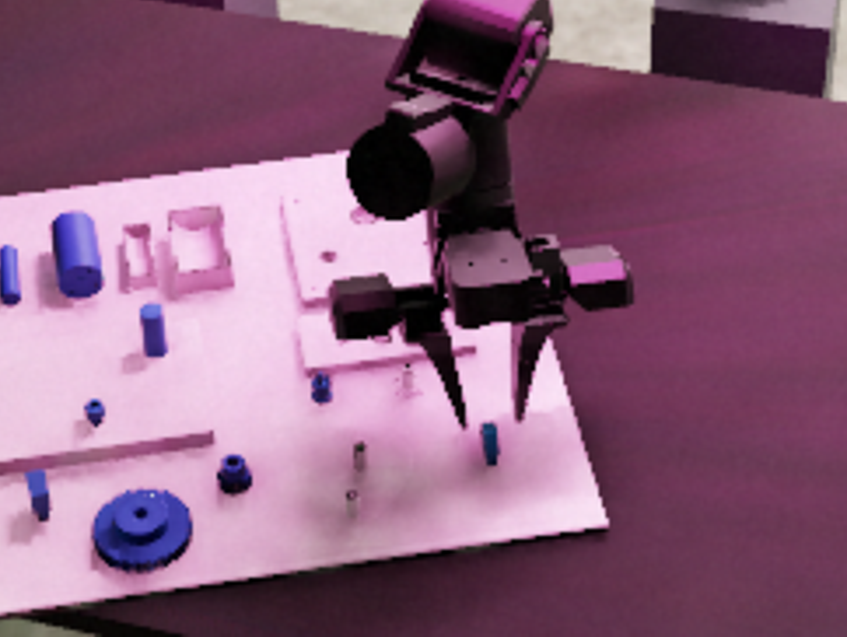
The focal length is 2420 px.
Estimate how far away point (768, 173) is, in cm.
175.4
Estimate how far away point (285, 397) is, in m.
1.59
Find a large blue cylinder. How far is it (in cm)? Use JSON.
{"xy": [78, 285], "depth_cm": 166.5}
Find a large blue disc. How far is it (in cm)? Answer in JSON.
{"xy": [124, 533], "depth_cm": 148.3}
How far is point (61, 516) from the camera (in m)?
1.52
